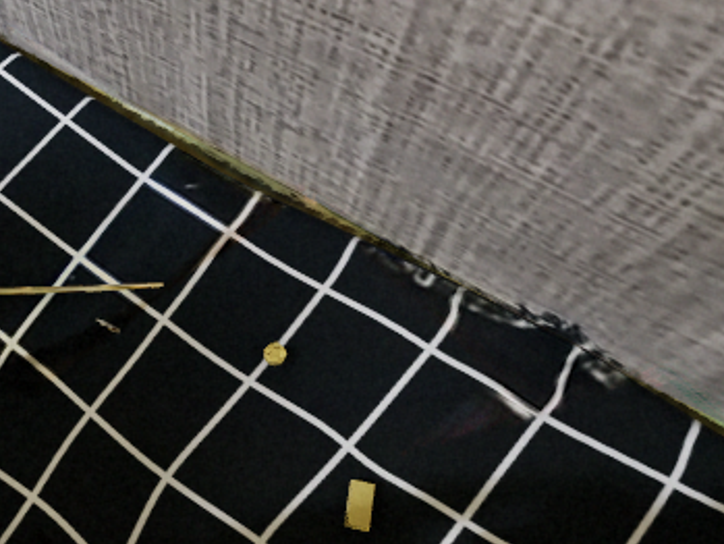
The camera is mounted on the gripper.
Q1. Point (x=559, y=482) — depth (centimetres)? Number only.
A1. 31.8

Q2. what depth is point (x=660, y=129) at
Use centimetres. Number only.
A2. 23.5

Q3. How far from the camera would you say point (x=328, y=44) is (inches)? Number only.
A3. 10.4

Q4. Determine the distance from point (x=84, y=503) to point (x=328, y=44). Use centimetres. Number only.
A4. 17.3

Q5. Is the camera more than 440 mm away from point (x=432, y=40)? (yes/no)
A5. No.

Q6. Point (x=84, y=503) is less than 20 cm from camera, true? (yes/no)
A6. No.

